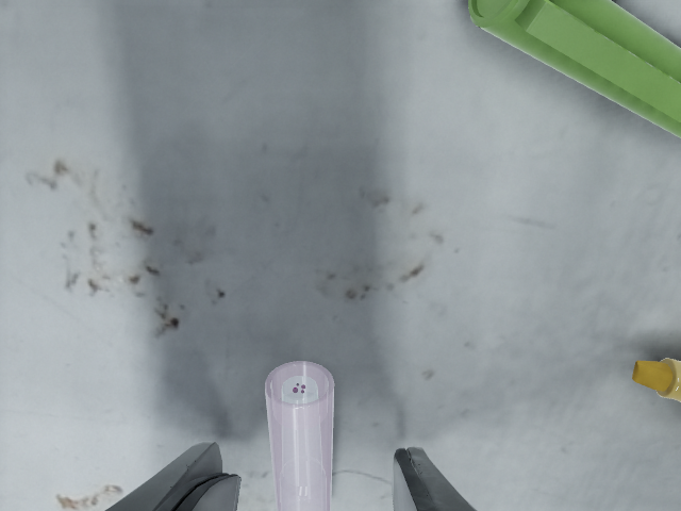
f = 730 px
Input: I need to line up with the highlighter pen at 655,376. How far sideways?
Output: right by 6.5 cm
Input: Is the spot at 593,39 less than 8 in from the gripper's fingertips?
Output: yes
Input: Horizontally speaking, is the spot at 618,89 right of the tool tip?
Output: yes
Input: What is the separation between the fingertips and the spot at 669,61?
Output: 9.0 cm
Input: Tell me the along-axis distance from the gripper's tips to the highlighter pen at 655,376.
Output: 0.5 cm
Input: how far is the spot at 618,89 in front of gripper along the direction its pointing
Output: 1.4 cm
